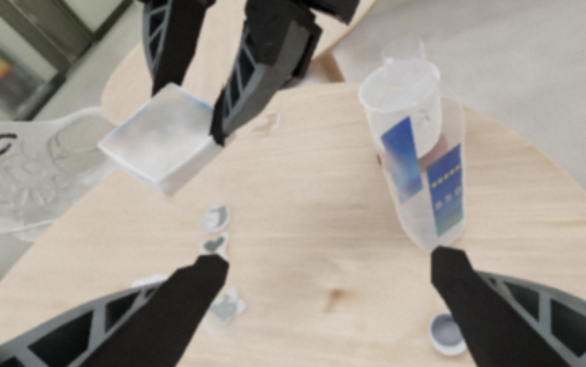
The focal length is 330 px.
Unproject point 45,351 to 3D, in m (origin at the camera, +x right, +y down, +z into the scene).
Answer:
(-0.051, 0.036, 0.073)

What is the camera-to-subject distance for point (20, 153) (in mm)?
1490

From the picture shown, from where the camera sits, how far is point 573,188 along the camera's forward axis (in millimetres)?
313

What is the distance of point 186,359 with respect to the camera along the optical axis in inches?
15.04

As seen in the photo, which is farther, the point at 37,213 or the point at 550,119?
the point at 37,213

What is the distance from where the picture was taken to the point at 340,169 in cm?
47.6

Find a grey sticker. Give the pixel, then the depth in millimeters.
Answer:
(235, 305), 398 millimeters

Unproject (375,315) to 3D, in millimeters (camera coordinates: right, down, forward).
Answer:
(85, 136, 319)

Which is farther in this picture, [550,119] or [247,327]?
[550,119]

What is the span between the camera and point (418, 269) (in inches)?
13.00

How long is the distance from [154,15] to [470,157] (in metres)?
0.360

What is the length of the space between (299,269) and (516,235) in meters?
0.242

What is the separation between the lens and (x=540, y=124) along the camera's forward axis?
128.4 cm

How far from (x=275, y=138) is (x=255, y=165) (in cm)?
6.5

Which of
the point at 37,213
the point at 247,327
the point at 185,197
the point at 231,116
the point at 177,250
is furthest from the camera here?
the point at 37,213

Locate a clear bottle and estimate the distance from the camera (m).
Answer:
(423, 139), 0.219 m

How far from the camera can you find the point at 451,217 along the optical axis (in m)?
0.296

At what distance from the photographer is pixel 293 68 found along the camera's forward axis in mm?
199

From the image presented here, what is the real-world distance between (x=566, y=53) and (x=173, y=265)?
6.343 ft
